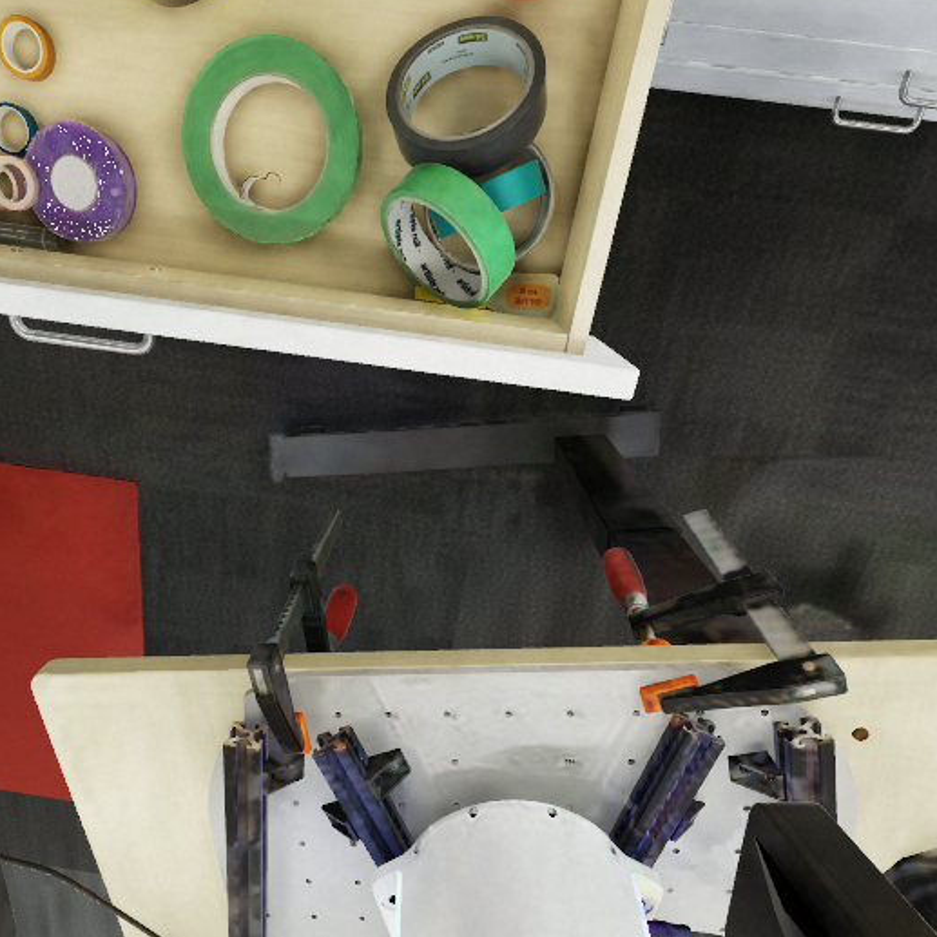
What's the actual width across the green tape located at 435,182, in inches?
3.5 inches
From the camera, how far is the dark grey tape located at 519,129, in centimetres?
39.6 centimetres
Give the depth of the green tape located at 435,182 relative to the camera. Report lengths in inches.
15.8 inches
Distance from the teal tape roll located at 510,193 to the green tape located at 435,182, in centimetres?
4.6 centimetres
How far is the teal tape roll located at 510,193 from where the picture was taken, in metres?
0.411 metres
